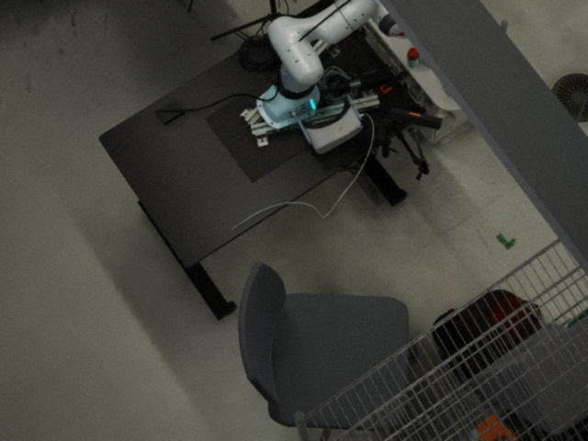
**Question:** In this picture, how far from the camera is the headset at (344, 130), in feet?
**Answer:** 14.1 ft

**Question:** Can you tell how far the point at (367, 399) is from the camera, in feet?
**Answer:** 14.4 ft

**Question:** Camera-to-point at (362, 0) range, in feet?
**Answer:** 13.3 ft

**Question:** Please verify whether the lens is less than 27 ft from the point at (288, 56). (yes/no)
**Answer:** Yes

**Question:** camera to the point at (267, 166) distance pls
Use feet.
**Answer:** 14.5 ft

